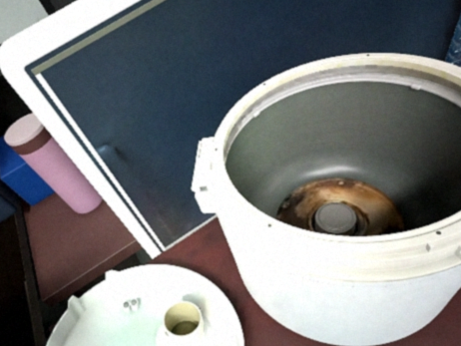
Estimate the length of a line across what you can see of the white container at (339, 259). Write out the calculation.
Real size ≈ 24.6 cm
Edges: (347, 55), (347, 345)
Size in pixels = 345 - 55 = 290 px
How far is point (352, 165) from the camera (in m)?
0.350
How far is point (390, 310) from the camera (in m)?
0.211
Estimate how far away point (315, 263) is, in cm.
18.8
